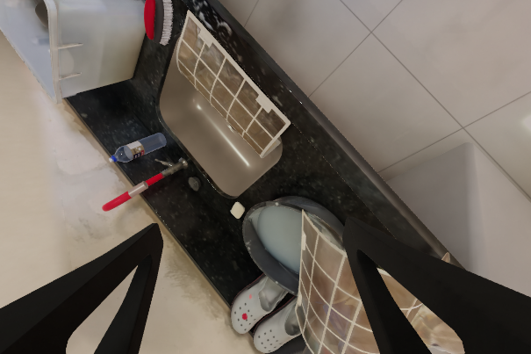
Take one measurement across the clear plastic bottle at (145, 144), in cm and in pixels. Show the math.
Real size ≈ 19.7 cm
Edges: (117, 156), (165, 137)
Size in pixels = √((165 − 117)² + (156 − 137)²) = 52 px
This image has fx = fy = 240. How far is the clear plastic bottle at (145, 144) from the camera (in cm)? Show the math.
Depth = focal length × real size / size in pixels = 240 × 19.7 / 52 = 90.9 cm
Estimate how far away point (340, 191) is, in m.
0.589
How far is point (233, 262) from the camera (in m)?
0.923
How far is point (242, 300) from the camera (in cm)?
81.0
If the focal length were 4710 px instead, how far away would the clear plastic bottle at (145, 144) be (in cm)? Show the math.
Depth = focal length × real size / size in pixels = 4710 × 19.7 / 52 = 1784.4 cm
